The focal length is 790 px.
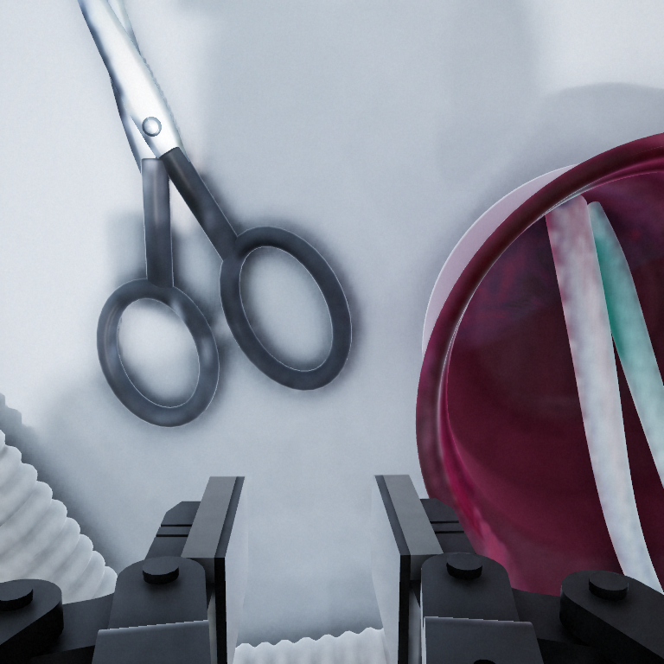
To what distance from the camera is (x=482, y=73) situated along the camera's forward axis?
0.247 metres

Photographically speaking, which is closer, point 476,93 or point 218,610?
point 218,610

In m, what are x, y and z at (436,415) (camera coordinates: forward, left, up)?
(0.188, -0.025, -0.020)

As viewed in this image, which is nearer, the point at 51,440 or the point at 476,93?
the point at 476,93

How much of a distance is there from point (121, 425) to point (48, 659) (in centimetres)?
17.6

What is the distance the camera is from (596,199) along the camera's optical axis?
0.252m

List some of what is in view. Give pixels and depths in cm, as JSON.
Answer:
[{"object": "scissors", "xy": [154, 159], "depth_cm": 24.2}, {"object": "white toothbrush", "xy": [590, 374], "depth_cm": 22.2}]

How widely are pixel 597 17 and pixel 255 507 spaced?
0.198 m

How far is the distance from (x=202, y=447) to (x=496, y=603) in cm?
18.6

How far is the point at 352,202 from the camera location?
0.255 meters

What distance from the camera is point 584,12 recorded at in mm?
244

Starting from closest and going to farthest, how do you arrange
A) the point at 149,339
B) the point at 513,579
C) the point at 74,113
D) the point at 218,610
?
the point at 218,610, the point at 513,579, the point at 74,113, the point at 149,339

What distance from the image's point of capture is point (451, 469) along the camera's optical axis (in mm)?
205

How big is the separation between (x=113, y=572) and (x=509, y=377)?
0.152 m

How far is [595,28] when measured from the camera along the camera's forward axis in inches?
9.67

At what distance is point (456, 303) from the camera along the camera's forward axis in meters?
0.178

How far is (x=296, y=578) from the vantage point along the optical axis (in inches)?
11.60

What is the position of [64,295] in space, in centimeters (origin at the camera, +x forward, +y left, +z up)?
(25.7, 8.7, 1.2)
